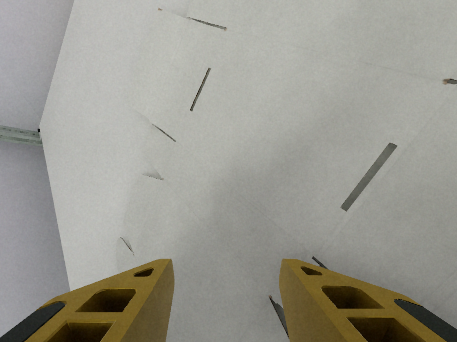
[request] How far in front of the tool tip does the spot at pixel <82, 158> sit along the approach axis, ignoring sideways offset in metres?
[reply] 0.284 meters more.
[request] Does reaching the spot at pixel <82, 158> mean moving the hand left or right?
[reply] My answer: left.
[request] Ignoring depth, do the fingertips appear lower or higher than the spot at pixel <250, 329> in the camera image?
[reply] The fingertips are higher in the camera image.
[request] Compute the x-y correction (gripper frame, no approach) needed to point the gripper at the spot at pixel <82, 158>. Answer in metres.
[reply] Move the gripper 0.234 meters to the left and 0.054 meters down.
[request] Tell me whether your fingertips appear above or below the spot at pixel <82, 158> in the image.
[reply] In the image, the fingertips are below the spot at pixel <82, 158>.
